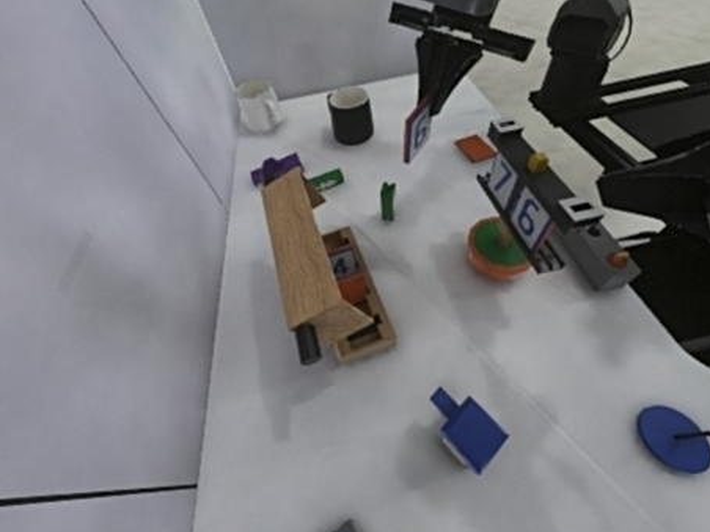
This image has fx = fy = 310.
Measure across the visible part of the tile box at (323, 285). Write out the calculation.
Physical size ≈ 24.2 cm
Opposite edges: (281, 175), (352, 360)
Apparent size = √((352 - 281)² + (360 - 175)²) = 198 px
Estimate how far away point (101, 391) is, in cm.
24.8
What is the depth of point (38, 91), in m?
0.250
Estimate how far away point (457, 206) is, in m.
0.534
